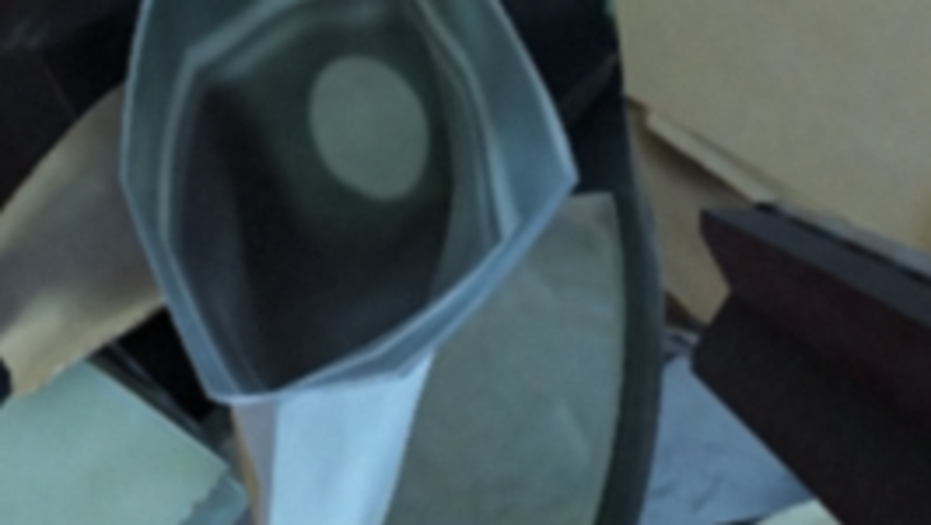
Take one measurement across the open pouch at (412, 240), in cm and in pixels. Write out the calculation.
Actual size ~ 5.6 cm
Opposite edges: (175, 321), (573, 186)
Size in pixels = sqrt((573 - 175)**2 + (321 - 186)**2) = 420 px
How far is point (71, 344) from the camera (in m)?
0.273
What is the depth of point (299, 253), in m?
0.205
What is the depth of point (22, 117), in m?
0.347
